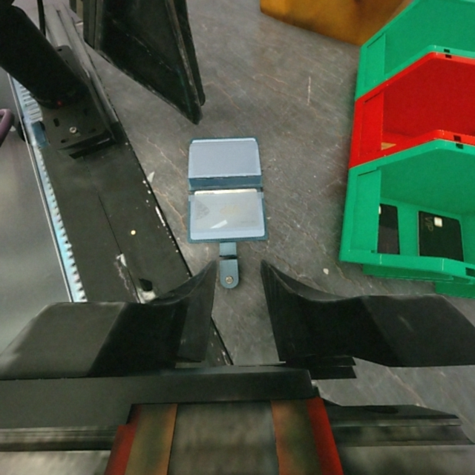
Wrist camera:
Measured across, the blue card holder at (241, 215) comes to 10 cm.
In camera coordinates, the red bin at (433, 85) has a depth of 17 cm.
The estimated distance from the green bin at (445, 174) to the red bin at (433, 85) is 12 cm.
